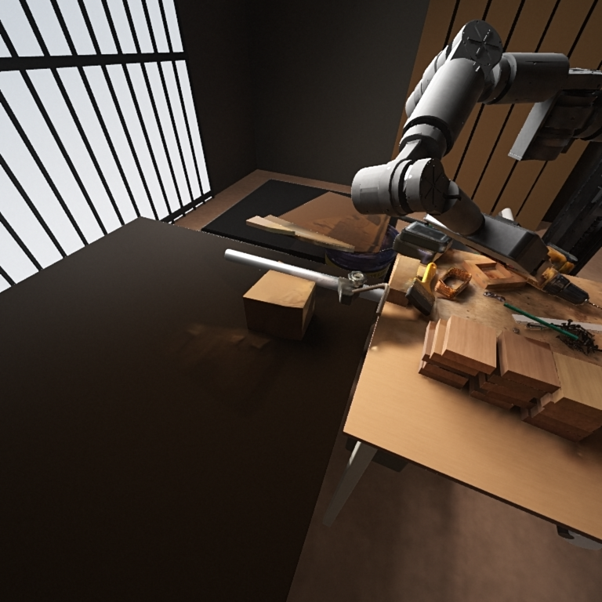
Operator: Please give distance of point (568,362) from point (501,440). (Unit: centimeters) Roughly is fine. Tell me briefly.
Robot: Best guess: 15 cm.
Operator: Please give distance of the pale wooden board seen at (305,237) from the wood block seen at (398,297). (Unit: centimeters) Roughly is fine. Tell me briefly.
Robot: Best guess: 47 cm.
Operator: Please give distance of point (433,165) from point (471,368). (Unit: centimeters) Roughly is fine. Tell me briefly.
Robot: Best guess: 29 cm.
